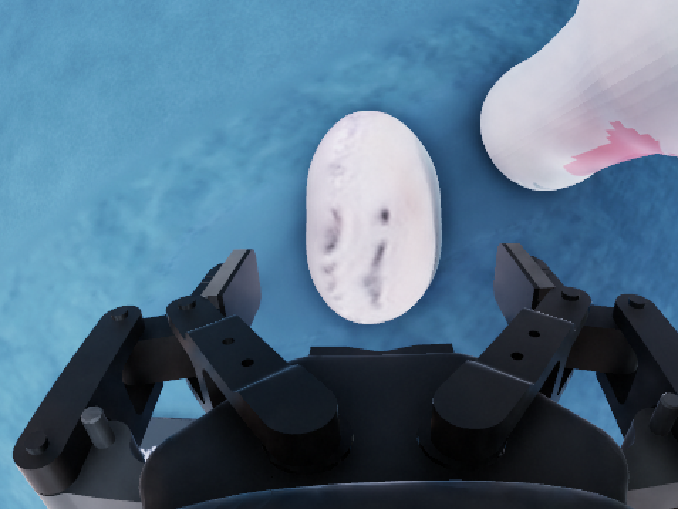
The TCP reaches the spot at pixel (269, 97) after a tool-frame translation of 5.5 centimeters to the left, 5.7 centimeters up and 8.3 centimeters forward.
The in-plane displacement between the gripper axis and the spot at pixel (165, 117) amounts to 11.5 centimeters to the left and 5.1 centimeters up.
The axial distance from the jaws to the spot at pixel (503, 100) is 4.4 centimeters.
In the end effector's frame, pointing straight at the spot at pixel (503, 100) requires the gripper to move up.
